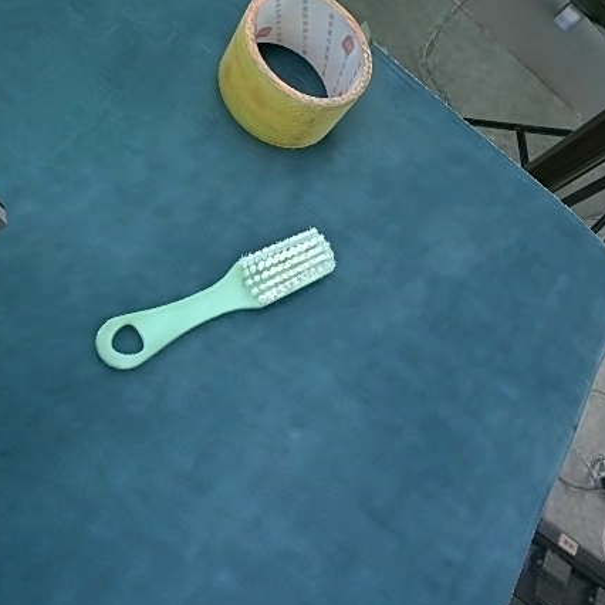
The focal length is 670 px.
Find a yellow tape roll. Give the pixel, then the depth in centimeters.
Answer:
(289, 110), 41.8 centimeters

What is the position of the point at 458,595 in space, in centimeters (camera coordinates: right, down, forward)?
(9.6, 18.2, 41.6)

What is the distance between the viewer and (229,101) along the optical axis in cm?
44.3

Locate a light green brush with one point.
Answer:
(246, 284)

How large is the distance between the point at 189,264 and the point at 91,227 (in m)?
0.06

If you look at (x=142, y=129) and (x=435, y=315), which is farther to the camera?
(x=435, y=315)

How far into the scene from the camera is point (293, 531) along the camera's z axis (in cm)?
38.3

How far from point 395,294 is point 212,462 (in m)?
0.17

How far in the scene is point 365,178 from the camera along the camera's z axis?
0.48m

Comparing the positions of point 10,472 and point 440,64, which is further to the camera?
point 440,64

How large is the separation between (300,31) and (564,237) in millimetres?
268

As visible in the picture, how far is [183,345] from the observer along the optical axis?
388mm

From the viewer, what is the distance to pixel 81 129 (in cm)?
40.0

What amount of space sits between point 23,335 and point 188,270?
10.2 cm

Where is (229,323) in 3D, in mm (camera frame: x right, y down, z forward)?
(-45, 13, 404)

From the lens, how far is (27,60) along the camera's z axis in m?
0.40

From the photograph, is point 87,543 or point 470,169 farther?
point 470,169

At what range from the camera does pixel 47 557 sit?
0.33 metres

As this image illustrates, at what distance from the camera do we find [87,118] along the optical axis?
1.324 feet
